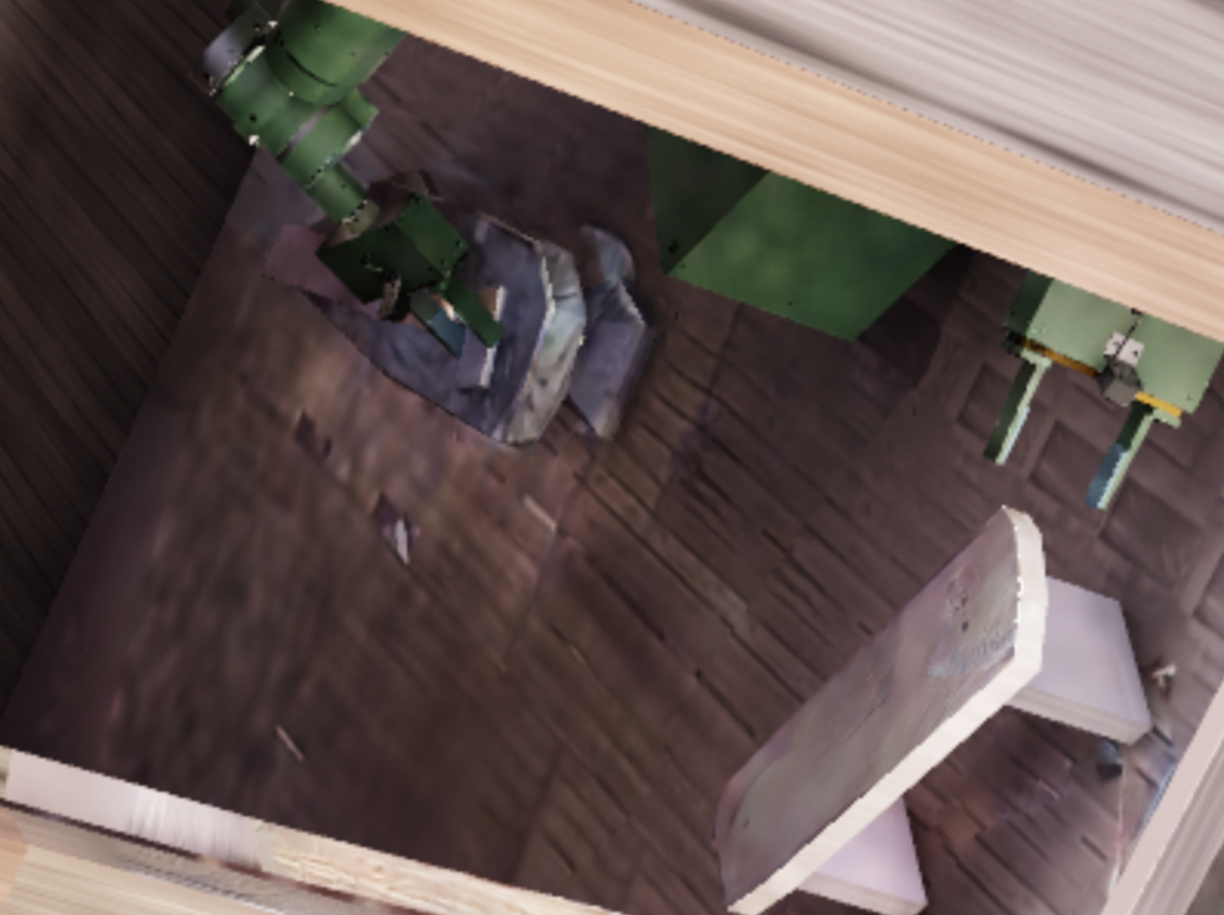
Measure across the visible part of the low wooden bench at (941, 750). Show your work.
Real size ~ 32.9 cm
Endpoints: (803, 889), (1098, 594)
Size in pixels = sqrt((1098 - 803)**2 + (889 - 594)**2) = 417 px
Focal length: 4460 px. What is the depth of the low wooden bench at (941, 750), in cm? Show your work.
Distance from the camera = focal length * real size / size in pixels = 4460 * 32.9 / 417 = 351.9 cm
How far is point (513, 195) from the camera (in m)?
4.49
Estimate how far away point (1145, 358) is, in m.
3.30
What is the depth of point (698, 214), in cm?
366.2
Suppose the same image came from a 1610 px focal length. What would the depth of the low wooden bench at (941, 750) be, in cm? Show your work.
Distance from the camera = focal length * real size / size in pixels = 1610 * 32.9 / 417 = 127.0 cm
